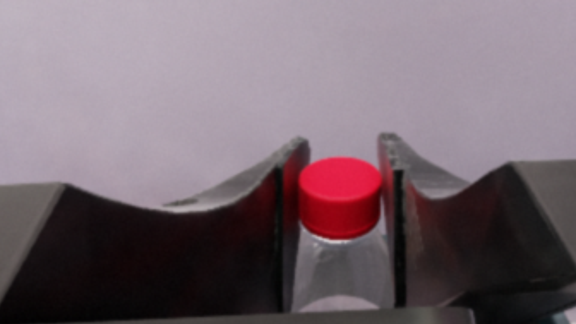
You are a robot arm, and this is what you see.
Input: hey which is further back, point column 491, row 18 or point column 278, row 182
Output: point column 491, row 18
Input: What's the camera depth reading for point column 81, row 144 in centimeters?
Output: roughly 61.5 cm
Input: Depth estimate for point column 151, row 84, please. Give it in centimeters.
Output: roughly 50.3 cm
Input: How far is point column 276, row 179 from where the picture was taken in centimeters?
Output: roughly 11.0 cm
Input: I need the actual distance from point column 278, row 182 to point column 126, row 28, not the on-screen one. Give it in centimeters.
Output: roughly 43.8 cm
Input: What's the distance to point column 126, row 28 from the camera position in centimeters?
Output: roughly 46.3 cm
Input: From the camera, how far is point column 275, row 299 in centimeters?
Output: roughly 11.2 cm
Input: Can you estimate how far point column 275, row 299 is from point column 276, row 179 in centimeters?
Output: roughly 3.7 cm
